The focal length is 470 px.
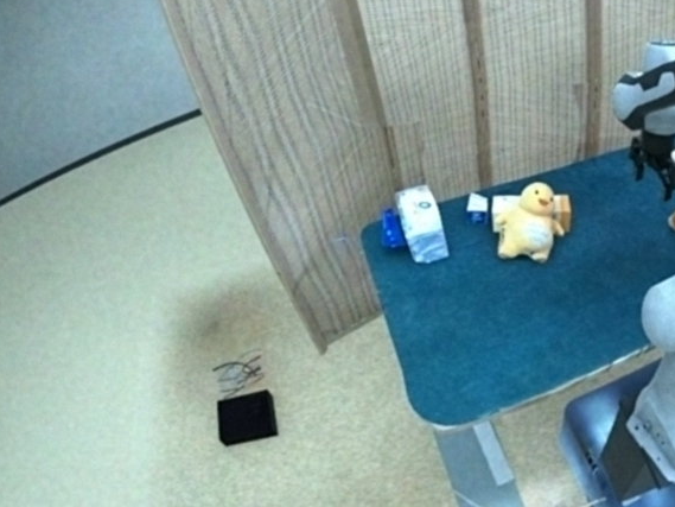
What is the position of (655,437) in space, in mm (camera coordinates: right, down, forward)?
(563, 346, 675)

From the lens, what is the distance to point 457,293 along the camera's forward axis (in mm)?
1128

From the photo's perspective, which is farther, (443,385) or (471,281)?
(471,281)

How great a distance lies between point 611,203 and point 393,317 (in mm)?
719

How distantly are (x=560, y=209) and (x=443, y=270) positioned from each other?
35.4cm

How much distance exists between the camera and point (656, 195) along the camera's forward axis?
1.161m

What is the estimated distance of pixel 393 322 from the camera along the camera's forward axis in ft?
3.679

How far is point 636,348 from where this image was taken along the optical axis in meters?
0.853

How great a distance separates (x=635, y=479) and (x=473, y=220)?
809 mm

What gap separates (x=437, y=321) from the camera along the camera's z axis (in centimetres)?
108.5

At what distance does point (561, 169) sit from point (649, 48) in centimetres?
75.6

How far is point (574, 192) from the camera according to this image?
1.272 metres

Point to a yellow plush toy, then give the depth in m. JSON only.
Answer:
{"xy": [516, 236], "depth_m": 1.102}

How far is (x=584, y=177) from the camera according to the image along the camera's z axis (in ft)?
4.303

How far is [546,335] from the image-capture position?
0.959 metres

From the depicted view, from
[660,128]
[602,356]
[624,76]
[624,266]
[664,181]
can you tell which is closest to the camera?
[624,76]

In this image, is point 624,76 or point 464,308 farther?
point 464,308

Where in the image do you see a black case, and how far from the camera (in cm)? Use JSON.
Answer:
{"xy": [244, 417], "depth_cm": 182.5}

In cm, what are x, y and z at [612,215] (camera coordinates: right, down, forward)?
(76.4, -10.5, 115.8)
